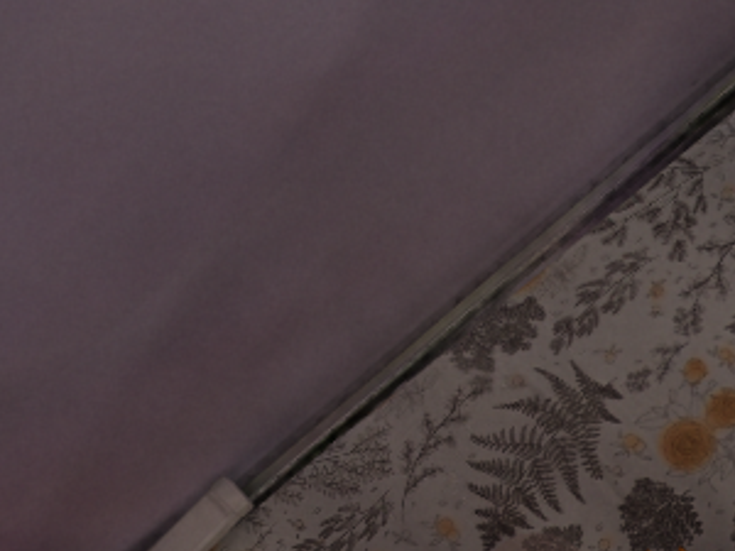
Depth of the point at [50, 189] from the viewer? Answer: approximately 1.06 metres
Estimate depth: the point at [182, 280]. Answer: approximately 1.25 metres
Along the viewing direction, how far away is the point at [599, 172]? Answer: approximately 1.60 metres
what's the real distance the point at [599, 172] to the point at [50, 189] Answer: approximately 0.65 metres
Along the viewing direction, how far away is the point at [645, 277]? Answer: approximately 1.55 metres
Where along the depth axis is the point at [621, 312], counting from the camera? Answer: approximately 1.55 metres
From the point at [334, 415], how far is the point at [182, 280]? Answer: approximately 0.38 metres
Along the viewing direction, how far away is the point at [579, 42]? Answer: approximately 1.37 metres
